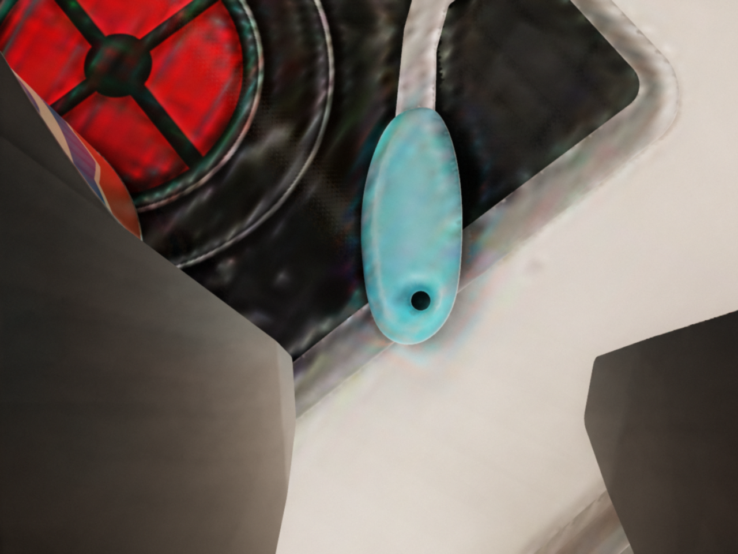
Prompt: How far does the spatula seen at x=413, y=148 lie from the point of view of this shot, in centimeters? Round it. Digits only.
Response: 15

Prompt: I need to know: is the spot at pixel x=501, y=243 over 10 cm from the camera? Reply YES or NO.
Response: YES

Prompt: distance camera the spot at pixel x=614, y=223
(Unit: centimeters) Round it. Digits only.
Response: 17

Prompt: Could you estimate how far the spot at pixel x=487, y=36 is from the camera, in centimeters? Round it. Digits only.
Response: 17

